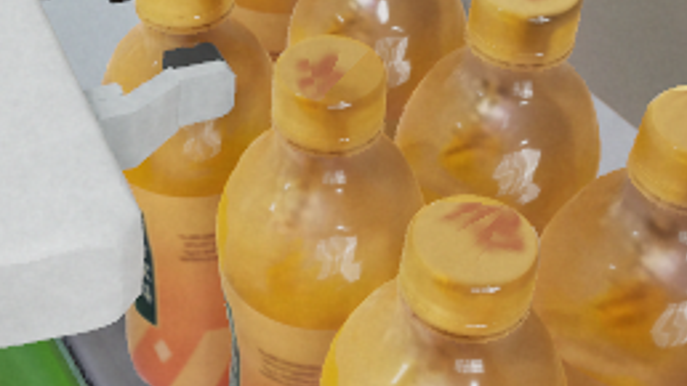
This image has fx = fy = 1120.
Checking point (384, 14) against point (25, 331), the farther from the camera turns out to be point (384, 14).
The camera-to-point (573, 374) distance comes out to 12.9 in.
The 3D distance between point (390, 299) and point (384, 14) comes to 4.9 in.
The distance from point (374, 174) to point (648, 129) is 2.8 in.
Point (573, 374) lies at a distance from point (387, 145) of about 3.3 in.
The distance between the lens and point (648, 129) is 11.4 in.
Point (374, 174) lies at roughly 12.4 in from the camera.
